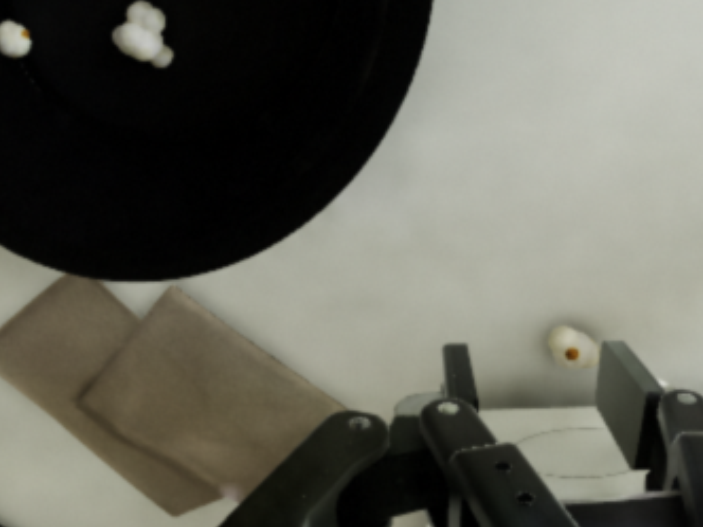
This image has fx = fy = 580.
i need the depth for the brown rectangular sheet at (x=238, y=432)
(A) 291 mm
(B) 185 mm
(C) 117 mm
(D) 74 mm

A

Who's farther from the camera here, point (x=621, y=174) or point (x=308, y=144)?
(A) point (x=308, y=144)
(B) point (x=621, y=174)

B

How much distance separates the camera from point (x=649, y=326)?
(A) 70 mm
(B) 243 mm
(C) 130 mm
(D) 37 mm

B

